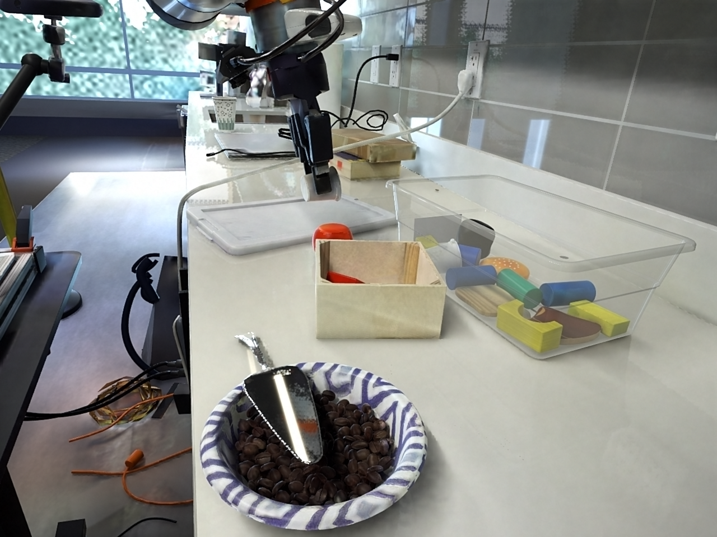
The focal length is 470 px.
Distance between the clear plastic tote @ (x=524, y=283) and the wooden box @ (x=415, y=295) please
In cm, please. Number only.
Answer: 10.6
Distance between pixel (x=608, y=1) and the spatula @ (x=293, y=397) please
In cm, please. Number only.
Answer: 72.7
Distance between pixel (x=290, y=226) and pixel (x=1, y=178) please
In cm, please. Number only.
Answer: 179.1
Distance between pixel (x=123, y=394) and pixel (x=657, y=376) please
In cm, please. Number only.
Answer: 98.3
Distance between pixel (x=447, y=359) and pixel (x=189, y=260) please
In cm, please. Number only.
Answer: 39.2
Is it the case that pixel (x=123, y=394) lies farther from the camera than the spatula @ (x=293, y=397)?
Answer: Yes.
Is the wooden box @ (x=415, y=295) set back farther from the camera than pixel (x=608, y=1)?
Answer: No.
